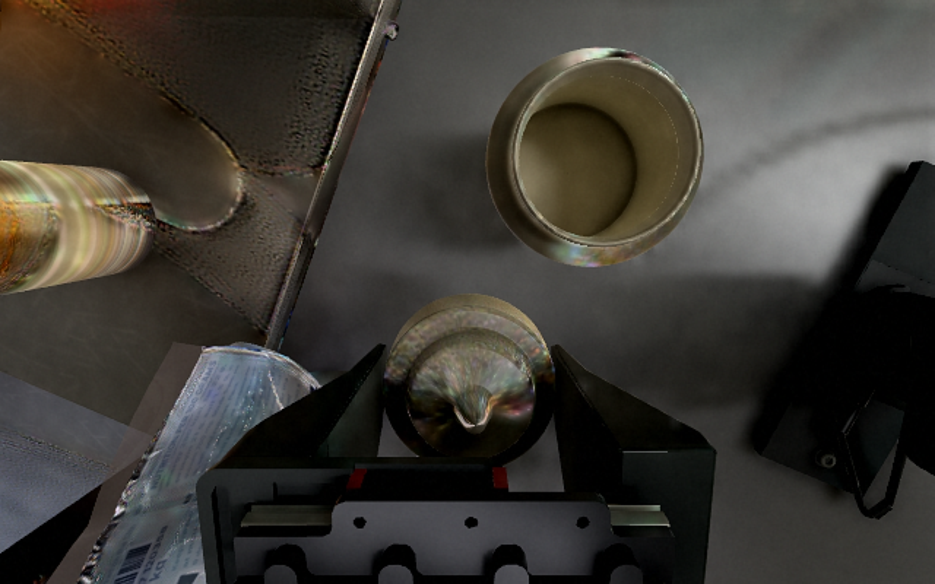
how much sideways and how much vertical for the gripper to target the cream cylindrical container at (592, 118)
Report lengths in m.
=> 0.060 m to the right / 0.097 m up.
Give the along-axis distance from the fingertip plane to the cream cylindrical container at (592, 118). Report lengths in m.
=> Around 0.100 m.
